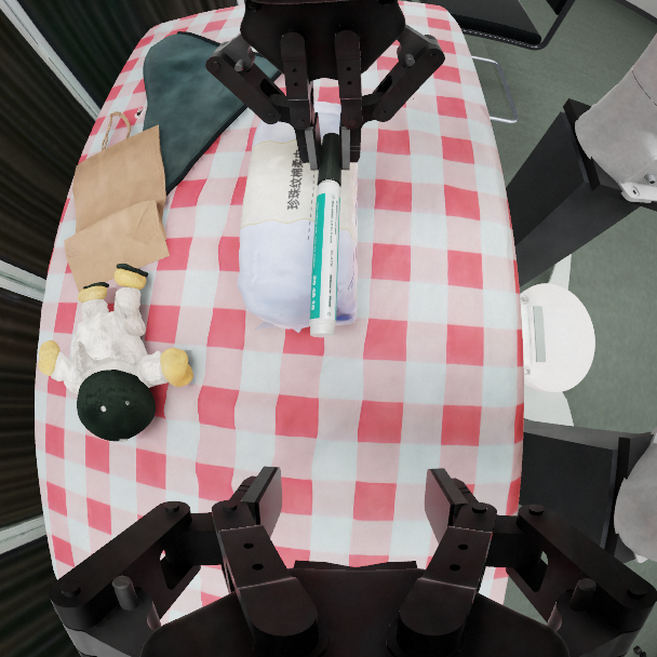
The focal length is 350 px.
Prompt: What's the distance to the spot at pixel (243, 230) from the camera position in centimeters?
Response: 25.6

Prompt: What's the distance to the spot at pixel (314, 476) from the camera position in centimeters?
Response: 32.0

Prompt: What's the distance to the brown paper bag at (121, 172) from the camera position in centimeters?
Response: 38.7

